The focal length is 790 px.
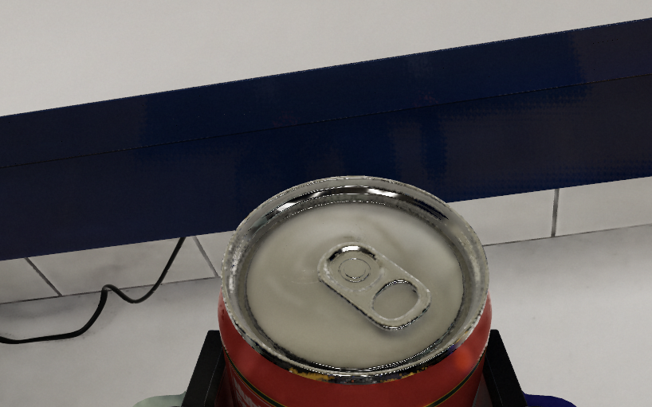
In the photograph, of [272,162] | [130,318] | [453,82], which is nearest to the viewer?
[453,82]

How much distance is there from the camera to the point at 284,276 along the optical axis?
16.0cm

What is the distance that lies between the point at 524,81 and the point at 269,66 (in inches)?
2.86

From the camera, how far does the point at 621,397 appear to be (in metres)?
0.791

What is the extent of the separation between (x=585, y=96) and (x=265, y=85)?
0.093 m

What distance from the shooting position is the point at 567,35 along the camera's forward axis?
20.9cm

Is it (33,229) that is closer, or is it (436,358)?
(436,358)

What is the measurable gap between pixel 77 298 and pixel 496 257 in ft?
1.691

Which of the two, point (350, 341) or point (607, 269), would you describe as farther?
point (607, 269)

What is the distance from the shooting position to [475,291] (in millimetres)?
156

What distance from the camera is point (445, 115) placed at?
0.234 metres

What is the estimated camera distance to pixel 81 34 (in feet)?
0.806

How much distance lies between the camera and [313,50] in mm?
222

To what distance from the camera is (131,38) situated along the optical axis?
0.787 ft

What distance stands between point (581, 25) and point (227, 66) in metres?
0.098

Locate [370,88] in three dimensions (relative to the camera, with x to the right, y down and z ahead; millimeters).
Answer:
(13, -33, 224)

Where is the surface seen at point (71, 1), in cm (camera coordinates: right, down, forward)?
(-8.3, -6.6, 25.7)
